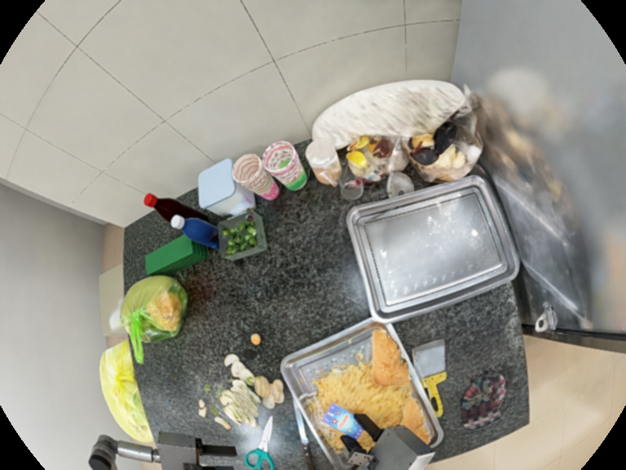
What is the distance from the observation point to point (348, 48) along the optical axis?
422mm

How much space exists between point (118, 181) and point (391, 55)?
0.87m

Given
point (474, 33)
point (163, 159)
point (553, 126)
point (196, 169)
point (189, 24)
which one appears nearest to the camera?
point (553, 126)

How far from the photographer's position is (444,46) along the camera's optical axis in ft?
1.37

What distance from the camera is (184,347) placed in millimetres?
647

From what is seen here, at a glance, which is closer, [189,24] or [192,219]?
[189,24]

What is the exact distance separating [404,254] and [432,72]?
1.622 feet

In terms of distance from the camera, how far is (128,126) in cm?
44.4

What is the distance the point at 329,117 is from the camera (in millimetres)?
563

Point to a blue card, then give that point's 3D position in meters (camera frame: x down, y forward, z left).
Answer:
(336, 419), at (0.368, 0.394, -0.047)

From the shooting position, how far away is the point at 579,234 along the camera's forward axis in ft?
0.78

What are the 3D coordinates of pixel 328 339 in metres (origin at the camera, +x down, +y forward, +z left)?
(0.240, 0.527, -0.035)

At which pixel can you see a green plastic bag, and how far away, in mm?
(154,308), 601 mm

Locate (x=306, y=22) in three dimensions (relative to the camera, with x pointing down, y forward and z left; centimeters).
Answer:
(-40.8, 34.8, 1.2)

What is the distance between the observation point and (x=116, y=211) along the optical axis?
2.457ft

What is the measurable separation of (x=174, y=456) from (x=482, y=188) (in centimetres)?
95.6

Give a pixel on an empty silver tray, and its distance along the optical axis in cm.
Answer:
(434, 241), 53.6 cm

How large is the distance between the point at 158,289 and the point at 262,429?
19.88 inches

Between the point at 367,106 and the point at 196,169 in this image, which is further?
the point at 196,169

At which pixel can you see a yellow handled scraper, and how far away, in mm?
[425,366], 465 mm

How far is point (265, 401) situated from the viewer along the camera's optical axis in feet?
1.76
